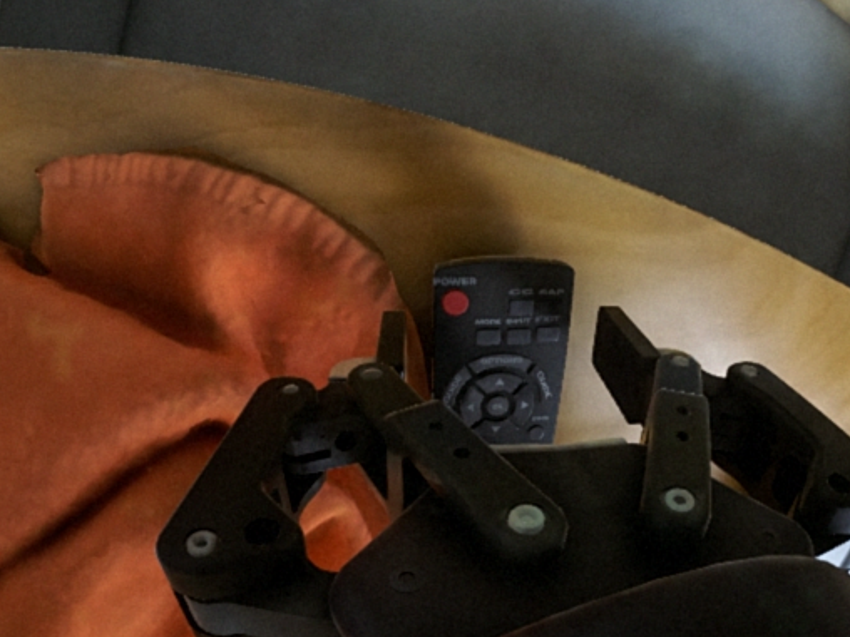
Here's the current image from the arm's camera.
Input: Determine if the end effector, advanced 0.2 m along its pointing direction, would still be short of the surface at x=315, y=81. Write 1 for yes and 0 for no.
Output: 1
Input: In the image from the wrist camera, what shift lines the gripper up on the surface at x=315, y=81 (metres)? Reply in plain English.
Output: To point right at the surface at x=315, y=81, I need to shift 0.101 m left and 0.091 m up.
